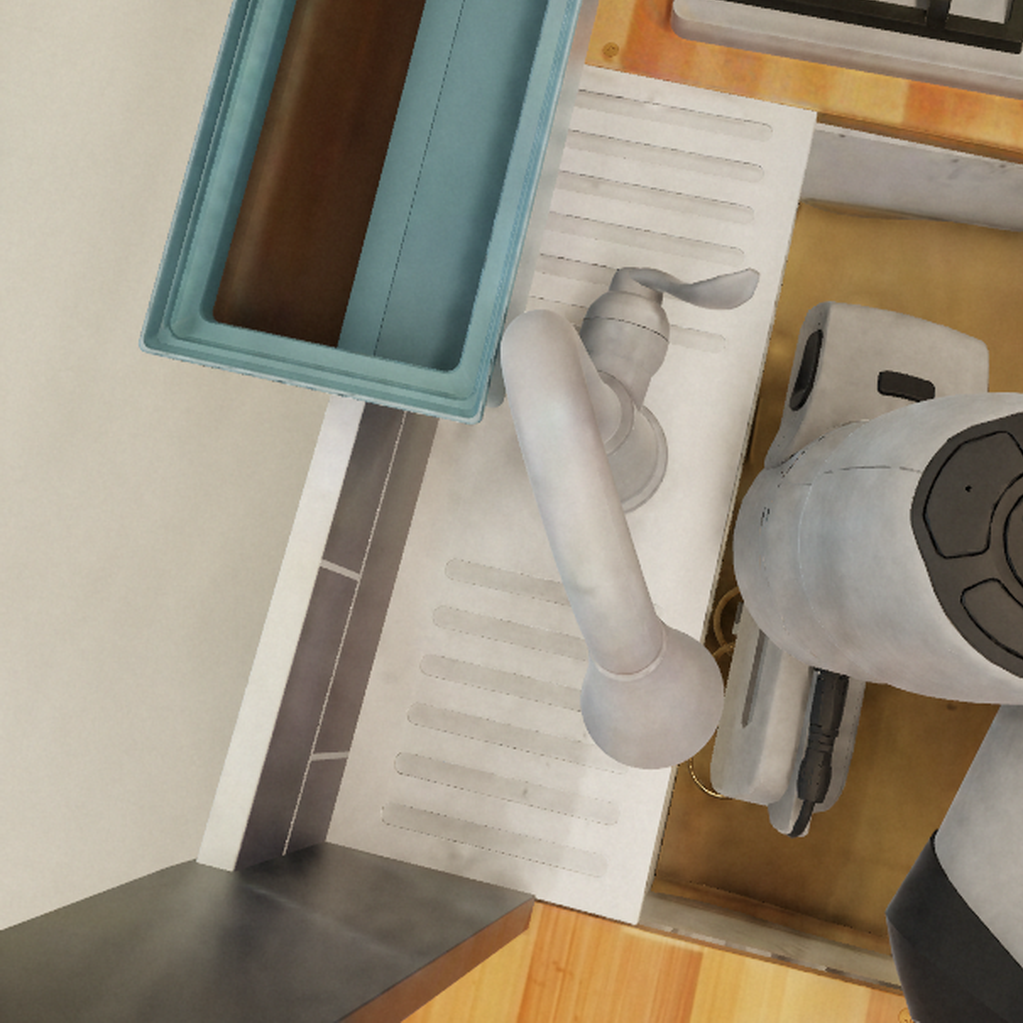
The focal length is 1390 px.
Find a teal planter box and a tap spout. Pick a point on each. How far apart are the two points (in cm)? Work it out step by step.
Teal planter box: pixel (420, 203), depth ≈ 46.5 cm
Tap spout: pixel (667, 675), depth ≈ 35.8 cm
Offset across the image ≈ 15.7 cm
Depth offset = 46.5 - 35.8 = 10.7 cm
Straight-line distance = √(offset across the image² + depth offset²) = √(15.7² + 10.7²) = 19.0 cm
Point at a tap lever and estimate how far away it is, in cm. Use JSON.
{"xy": [636, 303], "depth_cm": 50.1}
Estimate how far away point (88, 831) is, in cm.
109.5
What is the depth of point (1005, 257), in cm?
64.7
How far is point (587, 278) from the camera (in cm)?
57.0
